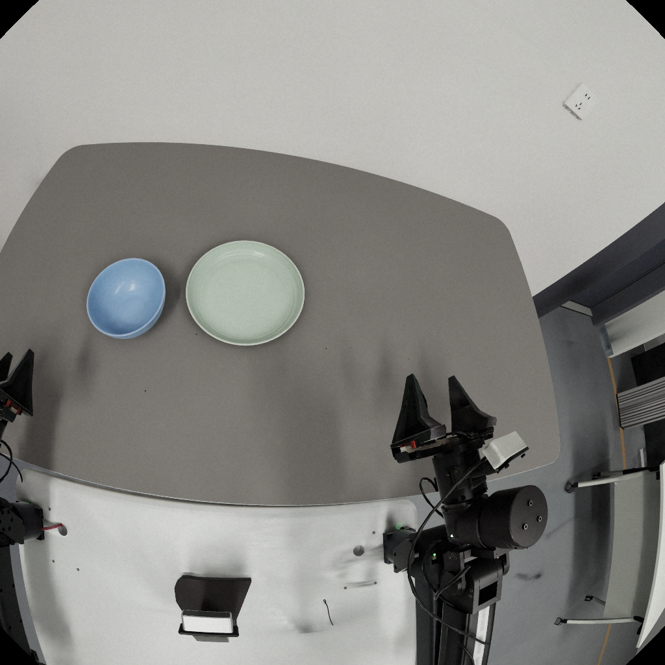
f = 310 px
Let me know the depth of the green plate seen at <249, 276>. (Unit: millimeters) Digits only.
516

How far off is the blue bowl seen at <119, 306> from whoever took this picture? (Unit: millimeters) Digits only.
423

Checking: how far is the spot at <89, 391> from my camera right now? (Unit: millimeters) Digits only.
365

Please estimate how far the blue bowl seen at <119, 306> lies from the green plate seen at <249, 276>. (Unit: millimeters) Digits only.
236

